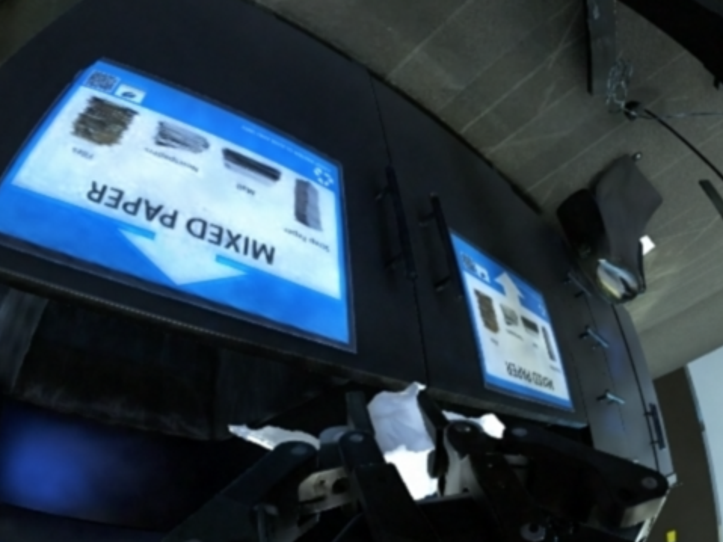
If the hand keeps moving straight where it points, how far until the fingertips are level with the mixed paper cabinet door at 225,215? 15.7 centimeters
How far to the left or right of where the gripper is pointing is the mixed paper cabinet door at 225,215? left by 9.4 centimeters
